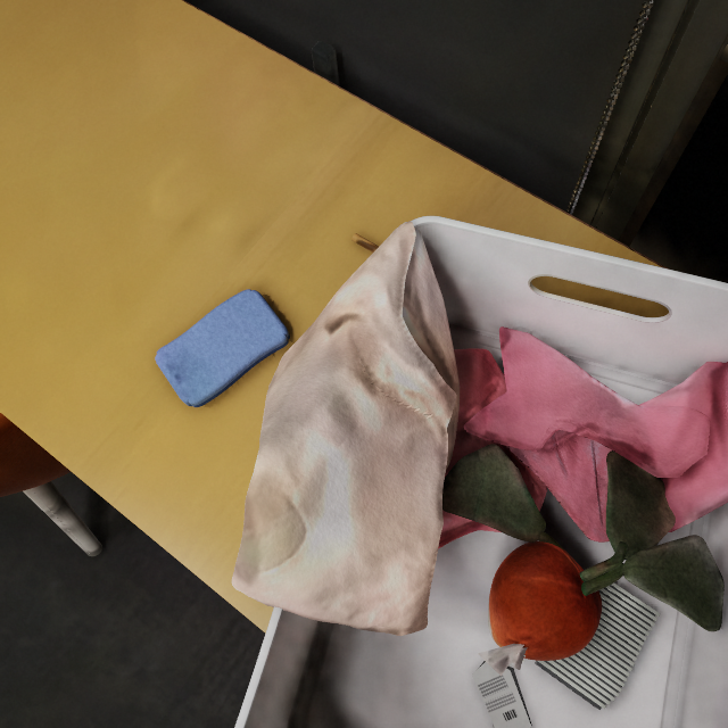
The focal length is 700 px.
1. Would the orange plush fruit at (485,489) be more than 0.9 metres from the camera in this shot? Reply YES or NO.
NO
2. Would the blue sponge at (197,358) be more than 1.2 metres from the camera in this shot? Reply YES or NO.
NO
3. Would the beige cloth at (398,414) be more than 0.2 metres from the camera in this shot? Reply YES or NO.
YES
